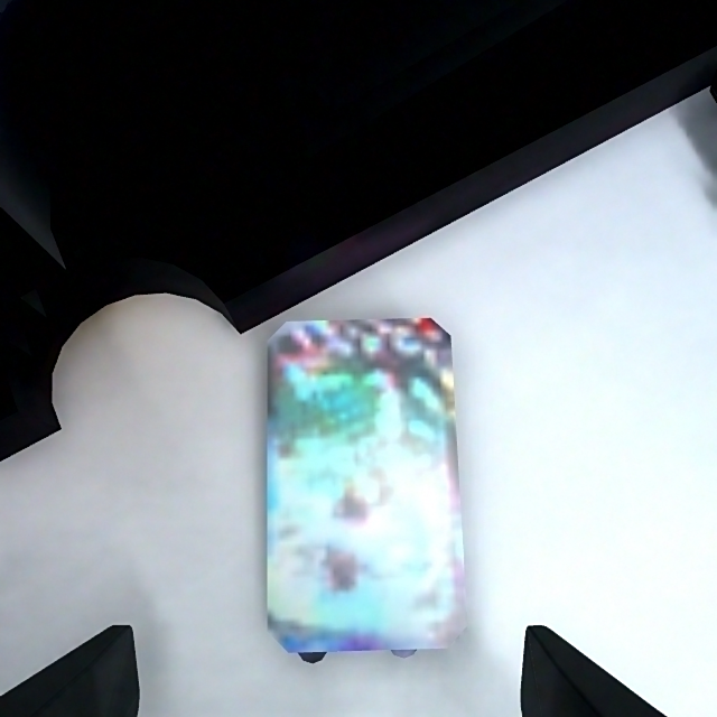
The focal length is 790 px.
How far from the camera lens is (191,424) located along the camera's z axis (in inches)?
7.03

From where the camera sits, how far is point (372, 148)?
169 mm

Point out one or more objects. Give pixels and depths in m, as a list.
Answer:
- long black slab (514, 127): 0.170 m

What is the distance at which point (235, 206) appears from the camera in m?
0.166

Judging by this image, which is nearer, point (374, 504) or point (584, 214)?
point (374, 504)

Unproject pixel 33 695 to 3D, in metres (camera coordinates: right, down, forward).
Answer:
(-0.036, 0.037, 0.087)

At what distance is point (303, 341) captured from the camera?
164 millimetres

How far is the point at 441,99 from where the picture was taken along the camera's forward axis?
171 mm

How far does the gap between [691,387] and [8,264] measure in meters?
0.146

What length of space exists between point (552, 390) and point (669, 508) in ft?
0.117

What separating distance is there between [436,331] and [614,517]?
0.189 feet

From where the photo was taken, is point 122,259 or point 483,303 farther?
point 483,303

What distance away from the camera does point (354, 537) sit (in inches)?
6.09

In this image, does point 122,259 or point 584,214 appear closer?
point 122,259

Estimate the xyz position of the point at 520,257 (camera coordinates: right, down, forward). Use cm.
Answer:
(3.8, -2.4, 18.8)

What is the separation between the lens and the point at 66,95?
0.110m

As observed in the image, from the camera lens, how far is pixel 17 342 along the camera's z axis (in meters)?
0.152

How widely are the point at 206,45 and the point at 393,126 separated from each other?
0.061 m
